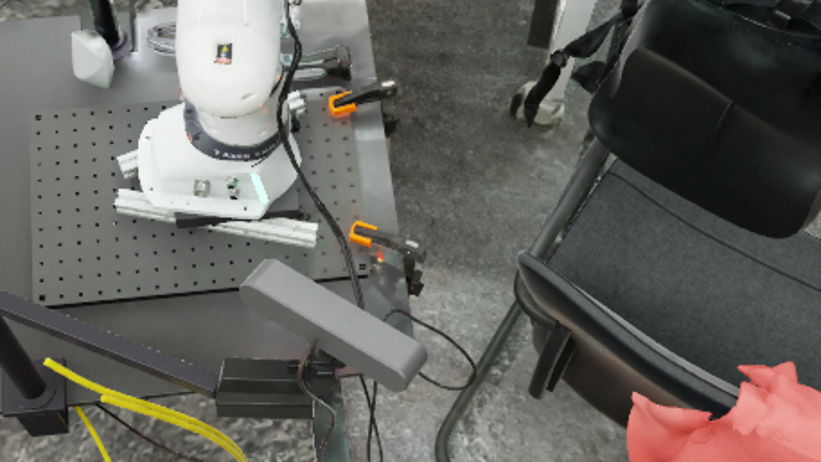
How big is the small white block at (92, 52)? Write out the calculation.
Actual size ≈ 7.3 cm
Edges: (92, 31), (92, 84)
Size in the image = 84 - 31 = 53 px
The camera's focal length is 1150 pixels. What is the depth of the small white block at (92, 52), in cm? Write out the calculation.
Depth = focal length · actual size / size in the image = 1150 · 7.3 / 53 = 158.4 cm
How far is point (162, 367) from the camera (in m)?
1.150
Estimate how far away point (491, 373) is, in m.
2.329
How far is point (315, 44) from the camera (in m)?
1.718
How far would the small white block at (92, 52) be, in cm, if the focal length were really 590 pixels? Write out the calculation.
Depth = focal length · actual size / size in the image = 590 · 7.3 / 53 = 81.3 cm
